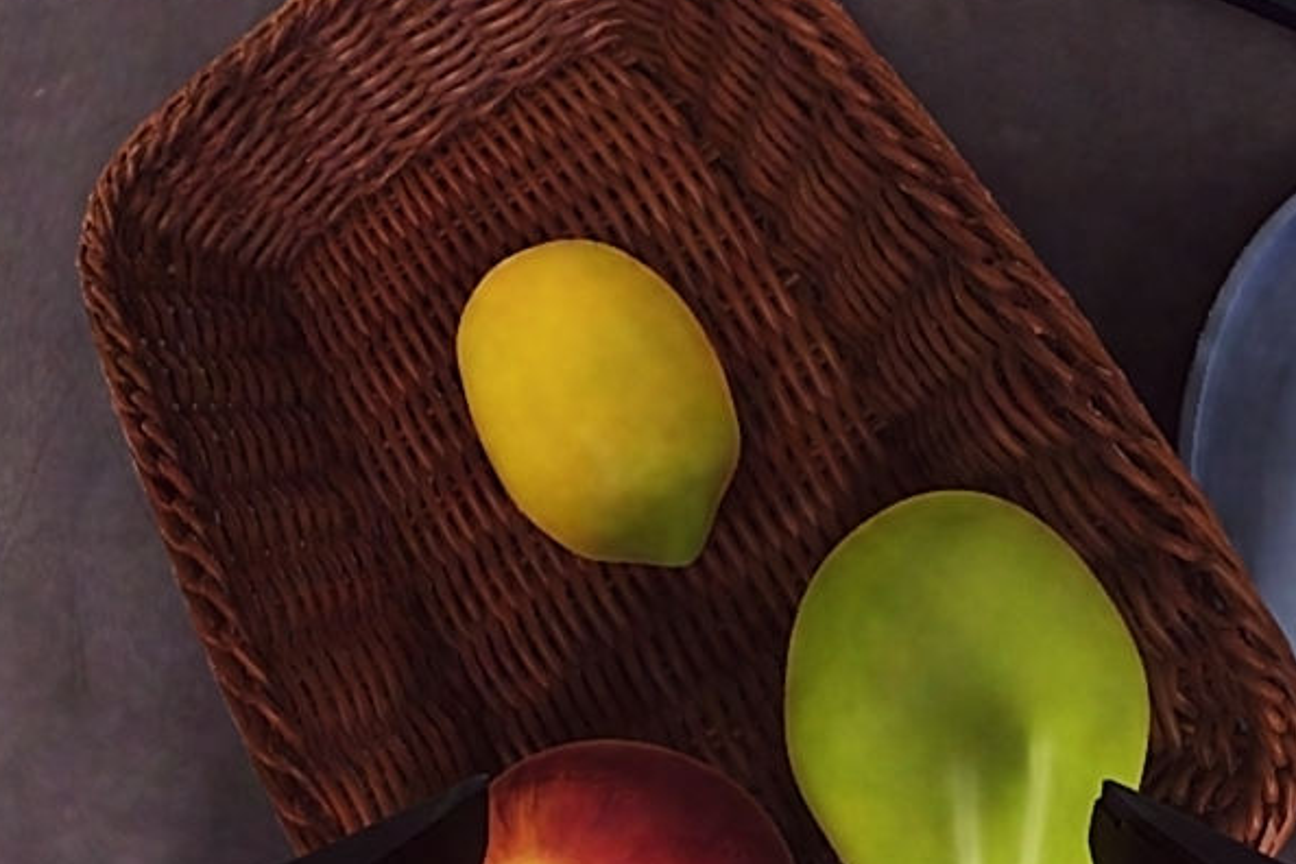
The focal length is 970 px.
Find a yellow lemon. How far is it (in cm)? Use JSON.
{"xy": [605, 387], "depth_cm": 18.0}
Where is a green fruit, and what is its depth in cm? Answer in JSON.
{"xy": [989, 712], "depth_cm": 14.4}
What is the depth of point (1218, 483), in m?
0.222
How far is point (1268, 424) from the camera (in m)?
0.226
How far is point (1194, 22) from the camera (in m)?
0.246
